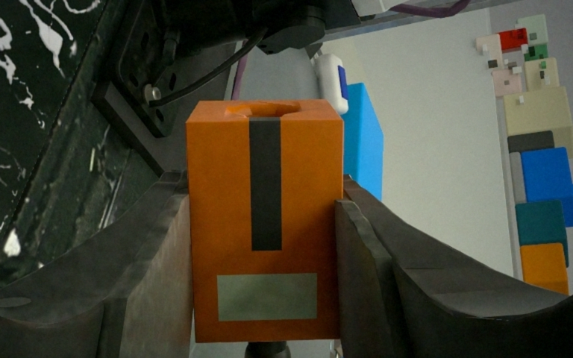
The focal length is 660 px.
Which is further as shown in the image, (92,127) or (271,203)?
(92,127)

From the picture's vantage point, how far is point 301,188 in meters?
0.128

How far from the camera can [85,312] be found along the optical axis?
0.068m

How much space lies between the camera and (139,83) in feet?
1.421

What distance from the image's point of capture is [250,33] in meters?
0.447

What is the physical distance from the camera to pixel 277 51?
1.568 feet

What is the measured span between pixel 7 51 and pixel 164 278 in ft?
0.945

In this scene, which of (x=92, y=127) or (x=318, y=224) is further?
(x=92, y=127)

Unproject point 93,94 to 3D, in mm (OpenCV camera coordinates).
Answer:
(-122, -53, 414)

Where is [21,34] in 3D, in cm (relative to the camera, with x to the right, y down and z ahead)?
(-14.4, -7.8, 35.6)

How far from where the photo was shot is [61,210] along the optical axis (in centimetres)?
37.4

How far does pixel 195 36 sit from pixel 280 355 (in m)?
0.357

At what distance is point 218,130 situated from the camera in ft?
0.407

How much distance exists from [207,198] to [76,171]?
0.286 metres

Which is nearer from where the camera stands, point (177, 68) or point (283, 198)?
point (283, 198)

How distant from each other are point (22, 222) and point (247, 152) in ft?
0.844

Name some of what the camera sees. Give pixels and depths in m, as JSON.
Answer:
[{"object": "orange rectangular block", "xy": [272, 265], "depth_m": 0.131}]

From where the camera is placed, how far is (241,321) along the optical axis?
0.134 meters
